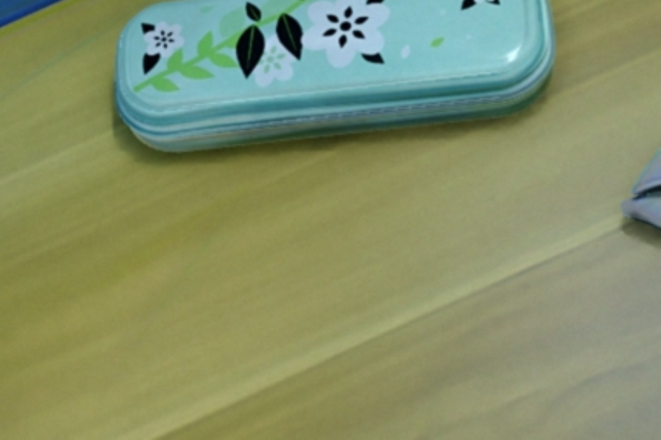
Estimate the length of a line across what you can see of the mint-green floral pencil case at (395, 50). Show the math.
Actual size ≈ 22.3 cm
Edges: (115, 81), (555, 33)
Apparent size = √((555 − 115)² + (81 − 33)²) = 443 px
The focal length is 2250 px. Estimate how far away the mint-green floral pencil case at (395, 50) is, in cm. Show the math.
Depth = focal length × actual size / apparent size = 2250 × 22.3 / 443 = 113.3 cm
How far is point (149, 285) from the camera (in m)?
1.131
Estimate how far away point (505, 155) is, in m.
1.125
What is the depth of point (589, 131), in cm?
112.2
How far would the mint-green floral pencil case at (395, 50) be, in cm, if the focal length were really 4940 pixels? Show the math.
Depth = focal length × actual size / apparent size = 4940 × 22.3 / 443 = 248.7 cm
